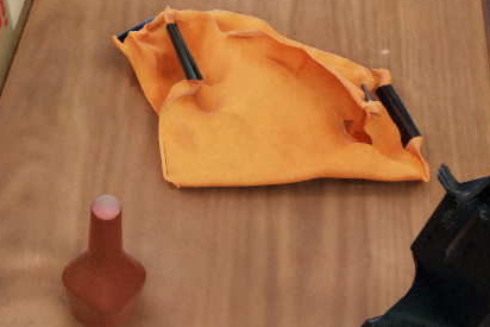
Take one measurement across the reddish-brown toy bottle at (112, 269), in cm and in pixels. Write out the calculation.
True size ≈ 3.8 cm
Edge pixels: (77, 254), (145, 283)
Size in the image = √((145 - 77)² + (283 - 254)²) = 74 px
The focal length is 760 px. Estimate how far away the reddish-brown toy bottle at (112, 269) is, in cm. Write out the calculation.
Distance = focal length · true size / size in the image = 760 · 3.8 / 74 = 39.0 cm
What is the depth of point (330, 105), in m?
0.490
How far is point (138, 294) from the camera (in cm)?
39.6
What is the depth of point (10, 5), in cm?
51.7
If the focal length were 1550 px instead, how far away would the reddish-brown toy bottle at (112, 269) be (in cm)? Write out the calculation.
Distance = focal length · true size / size in the image = 1550 · 3.8 / 74 = 79.6 cm
